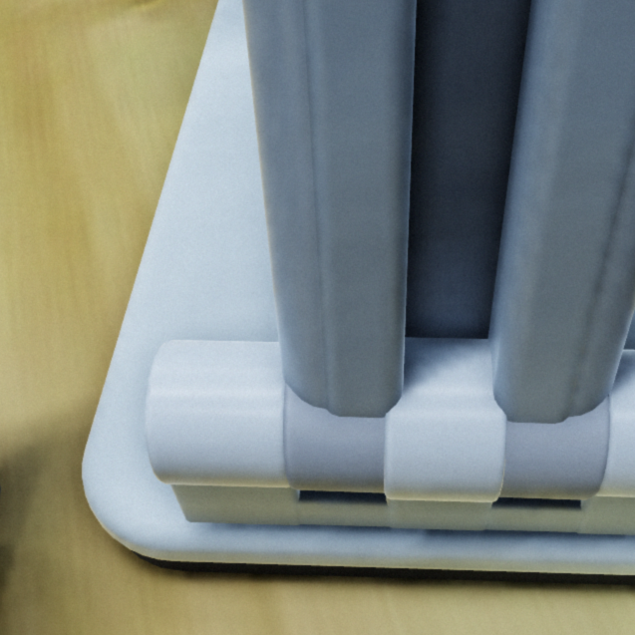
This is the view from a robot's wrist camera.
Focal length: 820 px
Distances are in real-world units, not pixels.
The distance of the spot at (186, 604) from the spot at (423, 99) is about 5.0cm.
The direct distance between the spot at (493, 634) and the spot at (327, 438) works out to 2.7cm.
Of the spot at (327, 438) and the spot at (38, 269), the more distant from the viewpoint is the spot at (38, 269).
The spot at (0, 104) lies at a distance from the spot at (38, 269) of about 3.7cm.
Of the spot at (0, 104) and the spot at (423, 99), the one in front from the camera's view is the spot at (423, 99).
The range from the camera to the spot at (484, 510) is 6.6cm.
